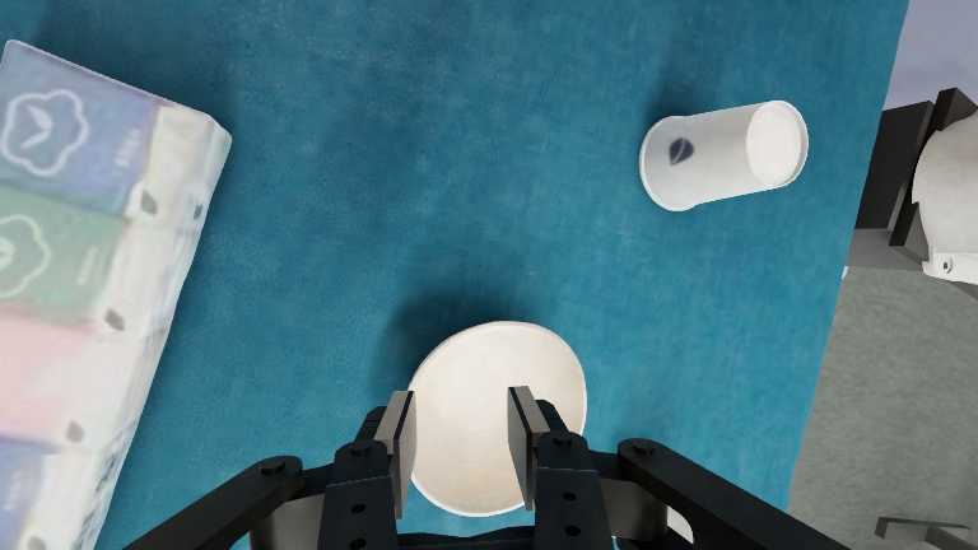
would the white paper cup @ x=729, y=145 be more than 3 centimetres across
Yes
